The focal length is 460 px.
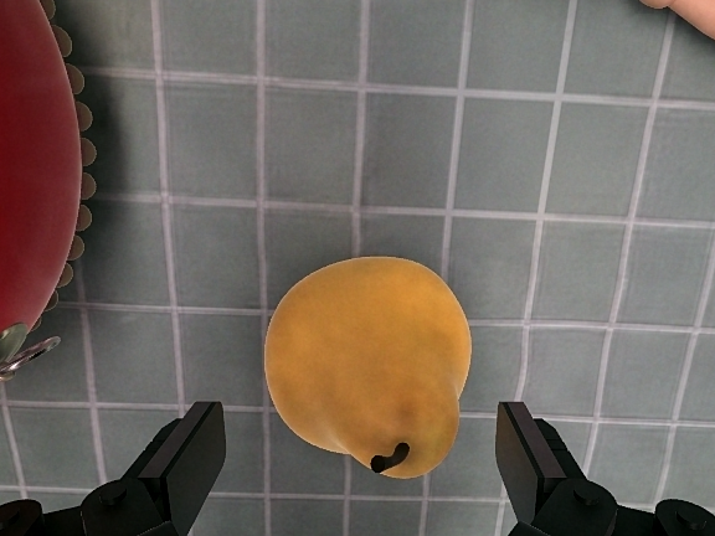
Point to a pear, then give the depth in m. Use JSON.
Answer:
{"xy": [350, 369], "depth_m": 0.134}

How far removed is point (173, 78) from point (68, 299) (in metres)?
0.11

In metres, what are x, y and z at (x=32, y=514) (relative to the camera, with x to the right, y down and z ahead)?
(-0.065, 0.050, 0.098)

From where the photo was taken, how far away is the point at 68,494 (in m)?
0.24

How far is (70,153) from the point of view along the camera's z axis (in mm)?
155

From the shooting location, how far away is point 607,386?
0.701 ft

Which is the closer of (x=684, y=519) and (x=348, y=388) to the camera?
(x=684, y=519)

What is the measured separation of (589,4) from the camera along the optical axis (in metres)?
0.17

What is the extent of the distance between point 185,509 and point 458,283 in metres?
0.13

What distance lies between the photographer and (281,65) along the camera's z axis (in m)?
0.18

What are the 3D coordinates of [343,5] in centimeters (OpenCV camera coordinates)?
(-0.5, -10.0, 17.7)

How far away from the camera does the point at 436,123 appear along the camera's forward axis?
0.19m

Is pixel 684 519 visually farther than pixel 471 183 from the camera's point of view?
No

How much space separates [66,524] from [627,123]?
0.728 ft

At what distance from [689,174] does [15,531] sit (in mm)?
244

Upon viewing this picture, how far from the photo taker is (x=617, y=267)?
19.9 centimetres

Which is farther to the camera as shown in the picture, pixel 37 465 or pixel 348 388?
pixel 37 465

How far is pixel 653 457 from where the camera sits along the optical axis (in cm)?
22.1
